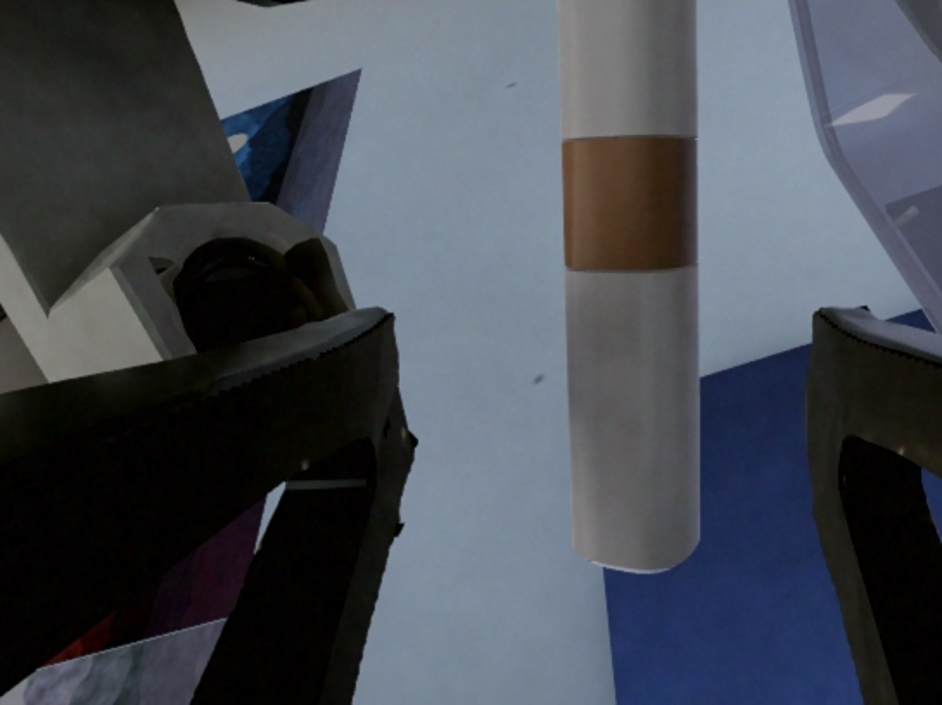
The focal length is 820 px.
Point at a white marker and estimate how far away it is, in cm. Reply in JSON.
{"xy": [621, 318], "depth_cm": 7.7}
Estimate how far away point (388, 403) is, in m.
0.08
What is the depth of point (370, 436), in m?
0.07
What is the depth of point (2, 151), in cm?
10.0
